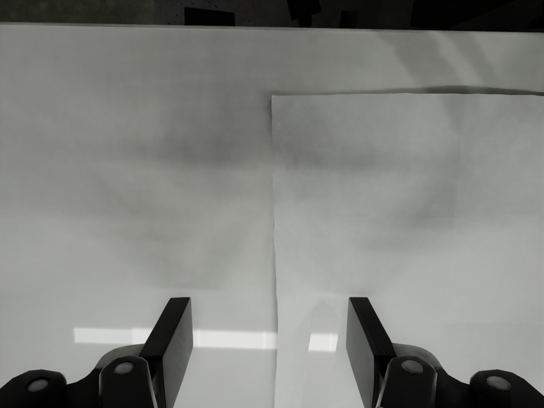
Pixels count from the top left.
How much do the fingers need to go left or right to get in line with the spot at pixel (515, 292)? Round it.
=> Right 4 inches.
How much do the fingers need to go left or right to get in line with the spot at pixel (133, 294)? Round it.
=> Left 2 inches.
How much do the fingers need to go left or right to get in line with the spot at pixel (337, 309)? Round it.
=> Right 1 inch.
